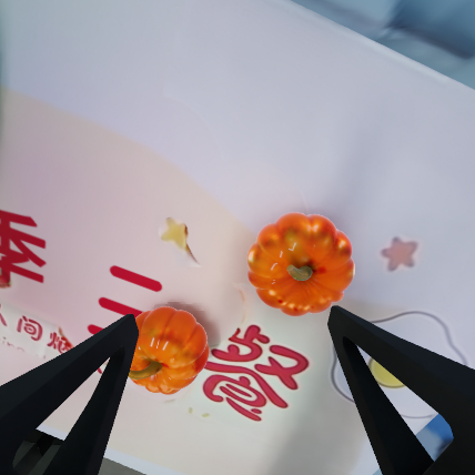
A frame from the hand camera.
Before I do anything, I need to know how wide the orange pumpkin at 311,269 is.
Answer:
Roughly 76 millimetres.
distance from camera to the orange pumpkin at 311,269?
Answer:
Roughly 159 millimetres.
